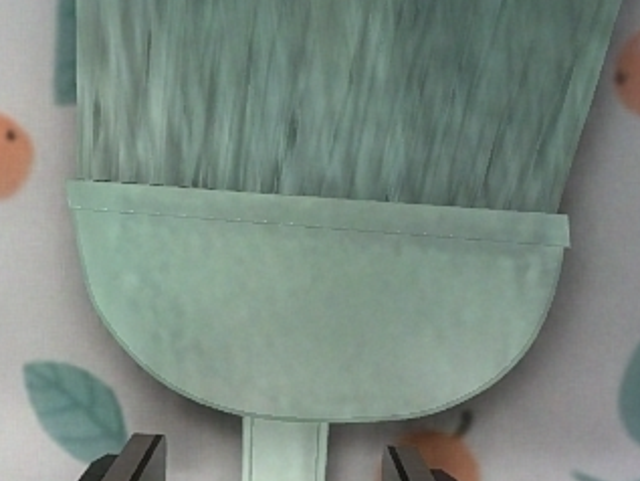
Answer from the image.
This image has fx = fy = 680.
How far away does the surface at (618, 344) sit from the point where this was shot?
0.159 m.
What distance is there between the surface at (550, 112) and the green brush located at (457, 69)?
0.022 m.
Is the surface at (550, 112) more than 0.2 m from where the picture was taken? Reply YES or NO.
NO.
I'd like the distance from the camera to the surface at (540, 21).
0.146 m.
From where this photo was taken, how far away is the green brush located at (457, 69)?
0.148 m.
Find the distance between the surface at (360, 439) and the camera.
0.162 m.
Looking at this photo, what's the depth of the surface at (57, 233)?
0.163 m.
